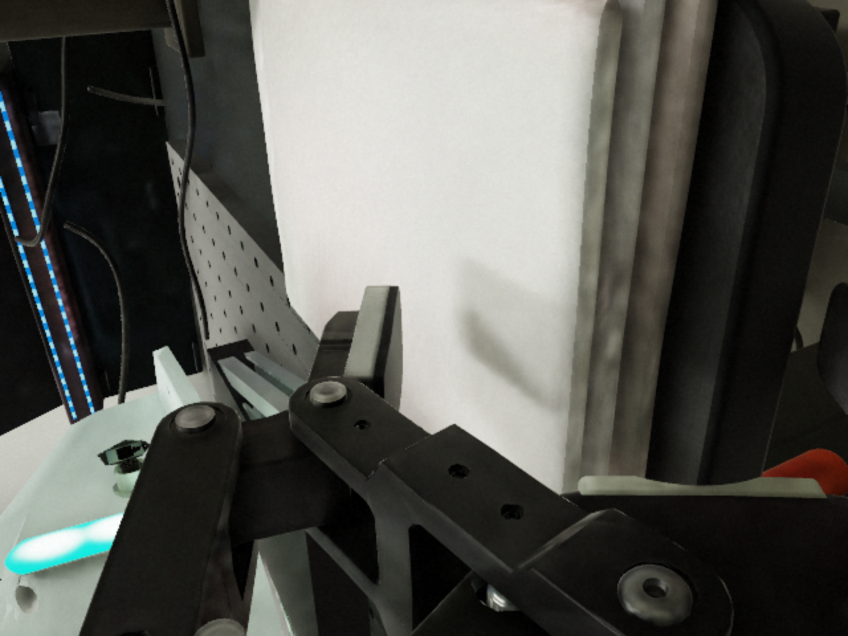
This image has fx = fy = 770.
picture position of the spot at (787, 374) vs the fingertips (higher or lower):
lower
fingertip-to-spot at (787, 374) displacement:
right 15.7 centimeters; down 15.7 centimeters; forward 21.9 centimeters
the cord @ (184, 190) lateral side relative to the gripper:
left
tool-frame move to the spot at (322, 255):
left 7.2 centimeters; down 2.0 centimeters; forward 6.4 centimeters
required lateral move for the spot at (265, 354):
left
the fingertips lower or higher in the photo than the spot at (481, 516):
higher
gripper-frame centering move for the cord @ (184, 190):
left 21.3 centimeters; down 9.5 centimeters
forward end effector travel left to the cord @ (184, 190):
34.0 centimeters
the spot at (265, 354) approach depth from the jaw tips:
21.0 centimeters
